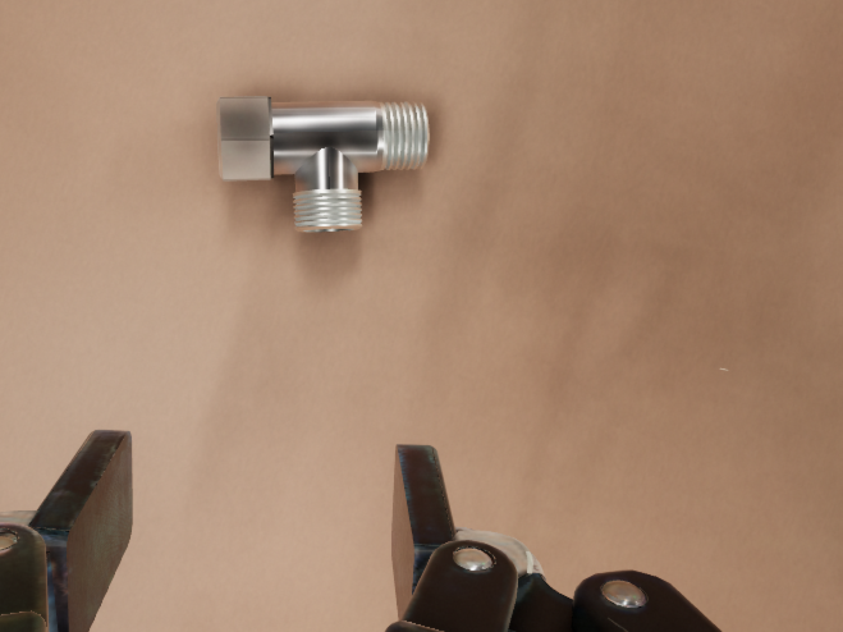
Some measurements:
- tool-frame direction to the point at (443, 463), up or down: down
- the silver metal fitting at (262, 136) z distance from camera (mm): 228
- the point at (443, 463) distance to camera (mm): 248
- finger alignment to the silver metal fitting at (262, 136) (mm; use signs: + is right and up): -8, 58
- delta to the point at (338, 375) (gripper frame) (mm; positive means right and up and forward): 12, -12, 88
